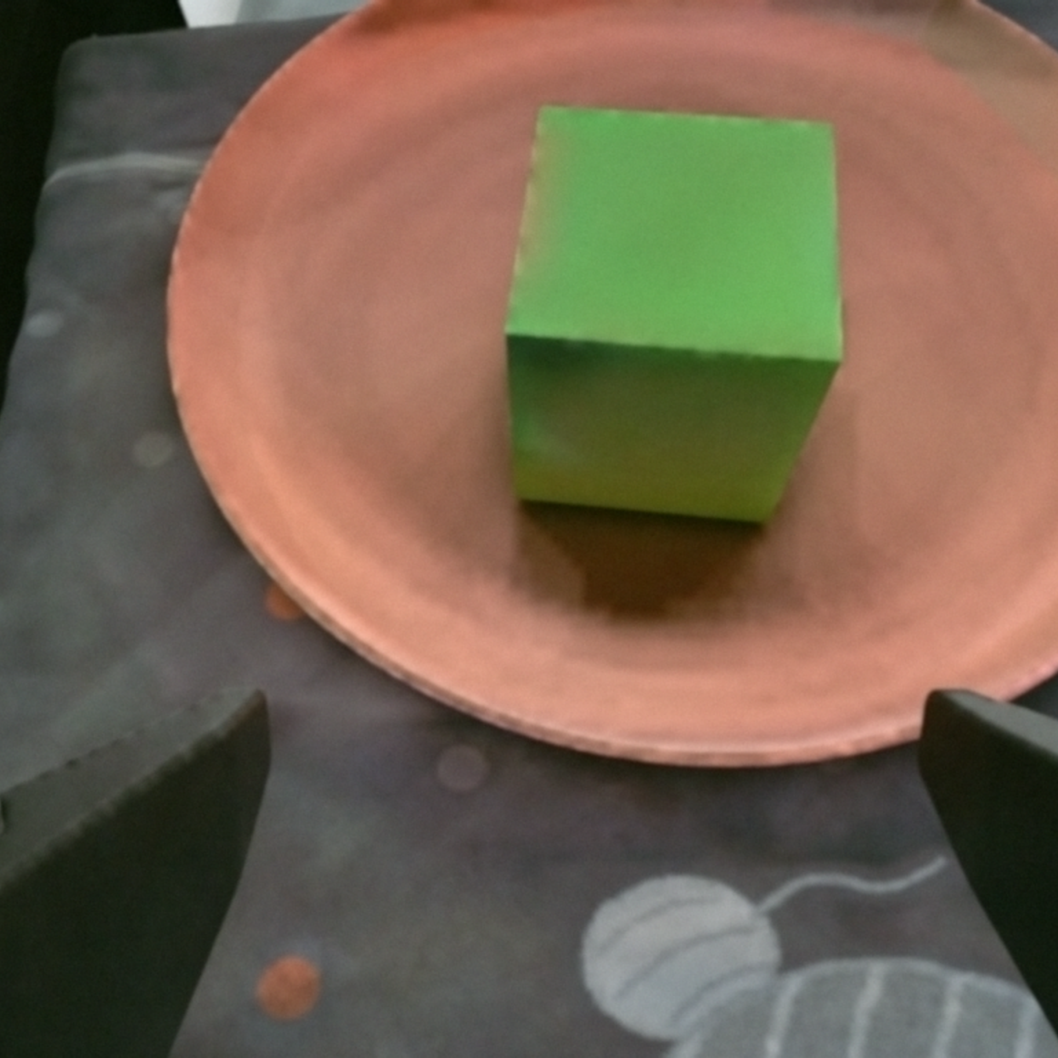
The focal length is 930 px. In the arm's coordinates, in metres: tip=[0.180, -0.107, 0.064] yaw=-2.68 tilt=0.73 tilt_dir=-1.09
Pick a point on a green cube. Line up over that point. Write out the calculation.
Green cube: pixel (712, 415)
Spot straight below the gripper: (575, 806)
Offset right in the picture ≈ 0.022 m
Offset up in the picture ≈ 0.056 m
Picture right, in the arm's axes = (cos(yaw), sin(yaw)) = (cos(-2.68), sin(-2.68)) = (-0.895, -0.445)
Picture up, in the arm's axes = (-sin(yaw), cos(yaw)) = (0.445, -0.895)
Move = offset right × picture right + offset up × picture up = 0.022 × (-0.895, -0.445) + 0.056 × (0.445, -0.895) = (0.005, -0.060) m
Goal = tip + move = (0.180, -0.107) + (0.005, -0.060) = (0.185, -0.167) m
Length of the move = √(0.005² + (-0.060)²) = 0.060 m
Lined up before moving (within 0.02 m)? 0.060 ≥ 0.02, so no
